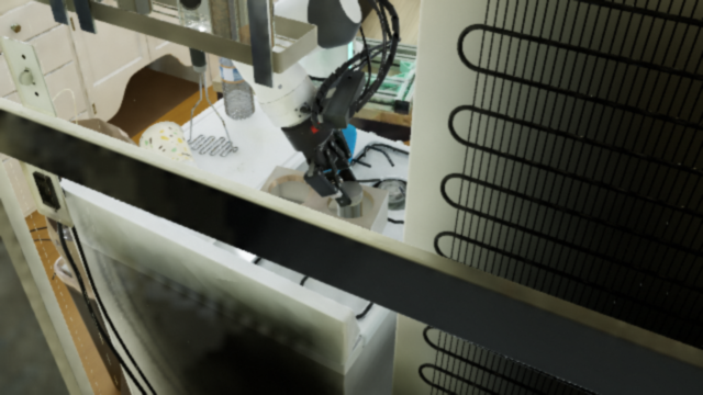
distance point (557,53) and point (202,121)
I need it in millimetres. Digits only.
966
distance point (381,125) and point (655,72)
I need it in millimetres. Digits only.
1160
distance point (312,89) and point (225,385)
I need it in millimetres. Digits only.
629
